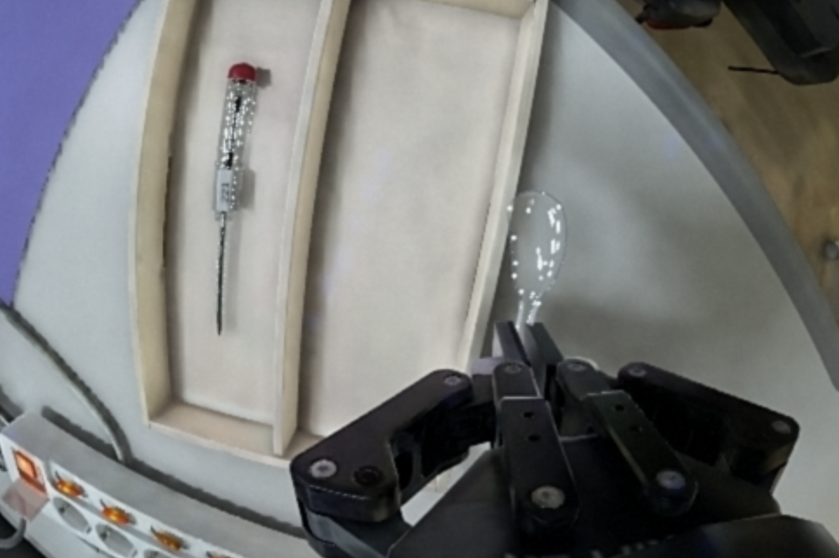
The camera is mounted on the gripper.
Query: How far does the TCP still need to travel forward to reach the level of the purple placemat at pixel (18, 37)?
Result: 5.2 cm
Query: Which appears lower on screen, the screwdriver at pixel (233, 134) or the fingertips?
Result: The fingertips
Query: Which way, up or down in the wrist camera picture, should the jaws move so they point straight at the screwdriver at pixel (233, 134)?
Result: Up
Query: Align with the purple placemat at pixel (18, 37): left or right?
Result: Left
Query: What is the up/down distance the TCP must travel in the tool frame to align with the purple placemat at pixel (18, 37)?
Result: 18.3 cm up
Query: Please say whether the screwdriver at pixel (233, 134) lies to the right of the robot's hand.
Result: Nope
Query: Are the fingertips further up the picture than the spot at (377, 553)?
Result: Yep
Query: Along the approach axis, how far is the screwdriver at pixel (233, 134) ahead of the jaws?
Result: 3.8 cm
